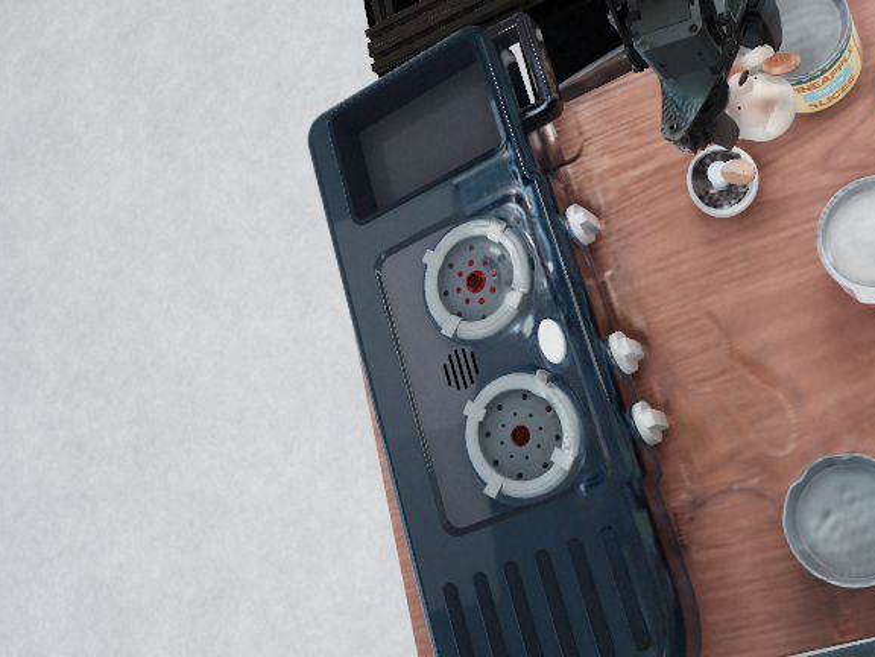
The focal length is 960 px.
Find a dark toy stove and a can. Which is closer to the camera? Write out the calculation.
Dark toy stove: pixel (535, 549), depth: about 60.0 cm
Can: pixel (857, 542), depth: about 48.9 cm
Compare the depths: 48.9 < 60.0
Answer: can
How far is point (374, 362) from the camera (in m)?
0.68
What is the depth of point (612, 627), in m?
0.57
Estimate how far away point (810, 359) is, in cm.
58.7
